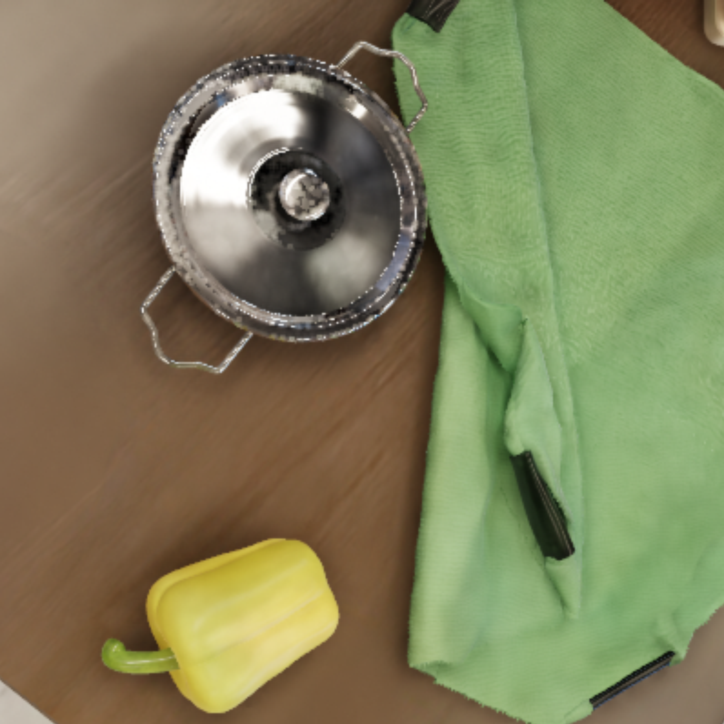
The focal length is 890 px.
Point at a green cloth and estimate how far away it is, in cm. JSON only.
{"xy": [544, 530], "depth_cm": 35.8}
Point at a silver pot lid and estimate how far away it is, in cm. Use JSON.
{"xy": [291, 237], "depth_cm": 30.8}
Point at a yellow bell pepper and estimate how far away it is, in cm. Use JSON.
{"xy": [235, 650], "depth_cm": 28.5}
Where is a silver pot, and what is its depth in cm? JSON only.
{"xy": [346, 57], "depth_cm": 32.7}
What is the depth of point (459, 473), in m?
0.35
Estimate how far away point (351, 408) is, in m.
0.35
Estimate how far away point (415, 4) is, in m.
0.36
